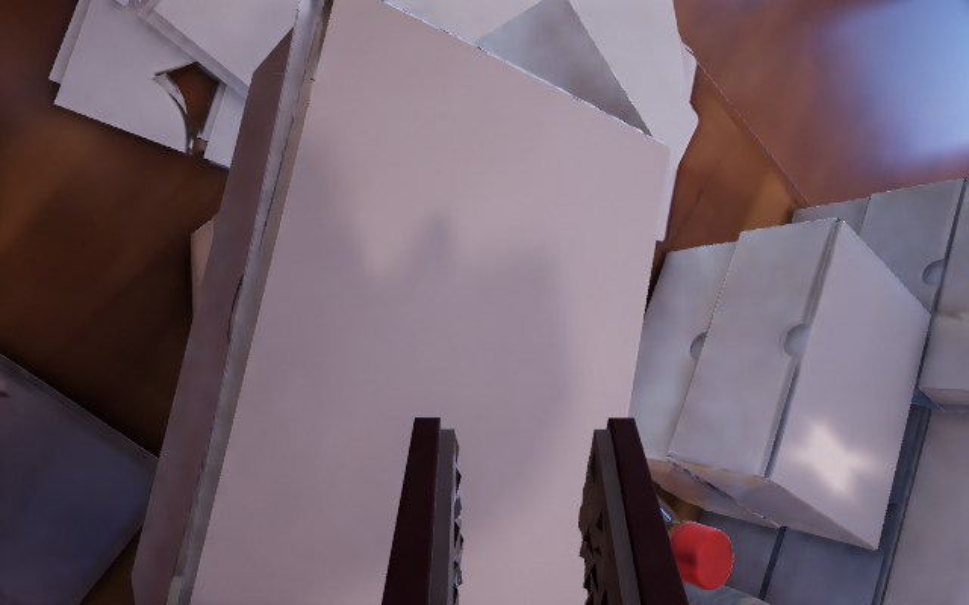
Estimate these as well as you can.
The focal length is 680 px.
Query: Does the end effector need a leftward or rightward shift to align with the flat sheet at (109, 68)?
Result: left
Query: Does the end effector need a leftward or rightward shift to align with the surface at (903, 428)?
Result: right
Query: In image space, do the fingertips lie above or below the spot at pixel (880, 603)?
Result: above
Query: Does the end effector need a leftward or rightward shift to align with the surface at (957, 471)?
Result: right
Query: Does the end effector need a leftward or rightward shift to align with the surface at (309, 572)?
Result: left
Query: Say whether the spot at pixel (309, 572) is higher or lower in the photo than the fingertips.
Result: lower
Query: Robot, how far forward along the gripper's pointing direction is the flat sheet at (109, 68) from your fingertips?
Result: approximately 260mm
